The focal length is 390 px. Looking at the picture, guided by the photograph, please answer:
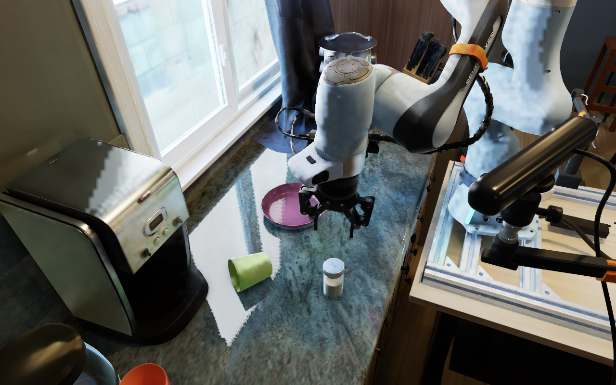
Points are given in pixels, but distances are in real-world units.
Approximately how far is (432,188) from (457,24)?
77.2 cm

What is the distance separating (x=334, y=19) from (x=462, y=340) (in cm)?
130.9

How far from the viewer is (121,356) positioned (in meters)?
0.781

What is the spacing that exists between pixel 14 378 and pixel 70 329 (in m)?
0.088

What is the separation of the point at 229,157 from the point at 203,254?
42.9 centimetres

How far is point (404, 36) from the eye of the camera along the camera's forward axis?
1.530m

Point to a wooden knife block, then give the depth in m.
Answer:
[417,72], 1.310 m

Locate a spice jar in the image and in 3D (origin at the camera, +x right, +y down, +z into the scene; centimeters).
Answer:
(331, 284), at (5.1, 19.6, 83.6)

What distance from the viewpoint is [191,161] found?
1.168m

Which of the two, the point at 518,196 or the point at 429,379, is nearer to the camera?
the point at 518,196

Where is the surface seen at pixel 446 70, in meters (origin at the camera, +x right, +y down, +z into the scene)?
(0.200, -0.177, 0.568)

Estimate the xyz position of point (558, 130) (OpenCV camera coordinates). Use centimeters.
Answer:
(24.8, -6.1, 38.7)

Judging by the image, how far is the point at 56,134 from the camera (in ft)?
2.440

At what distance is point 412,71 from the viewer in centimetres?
132.3

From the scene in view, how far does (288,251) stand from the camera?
98.6 cm

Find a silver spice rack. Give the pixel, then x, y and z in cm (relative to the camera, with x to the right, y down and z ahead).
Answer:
(340, 43), at (9.8, -44.4, 117.1)

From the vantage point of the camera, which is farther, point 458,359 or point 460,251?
point 458,359

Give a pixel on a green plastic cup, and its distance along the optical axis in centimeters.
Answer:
(248,267), 86.4 centimeters

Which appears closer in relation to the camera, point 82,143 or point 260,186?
point 82,143

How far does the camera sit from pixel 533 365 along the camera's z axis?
1179mm

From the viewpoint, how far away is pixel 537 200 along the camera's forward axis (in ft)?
1.283

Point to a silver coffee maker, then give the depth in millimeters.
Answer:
(126, 264), 650 millimeters
